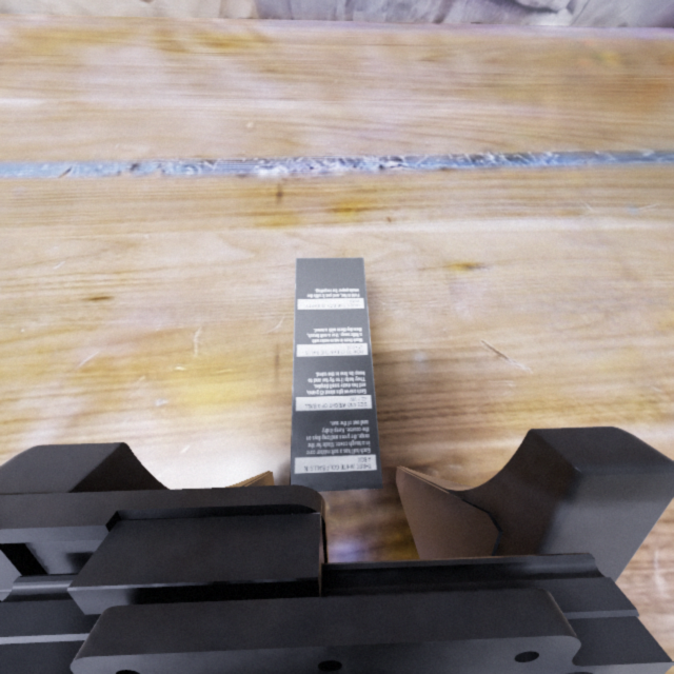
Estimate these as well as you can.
### Guess how far the golf ball box located at (339, 296) is from the lens. In m, please. Answer in a sentence.
I'd estimate 0.15 m.

### Pick the nearer of the spot at pixel (278, 110) and the spot at pixel (135, 363). Tell me briefly.
Closer: the spot at pixel (135, 363)

### From the camera, how far is the spot at pixel (432, 242) (m)? Tell me briefly.
0.22 m, roughly.

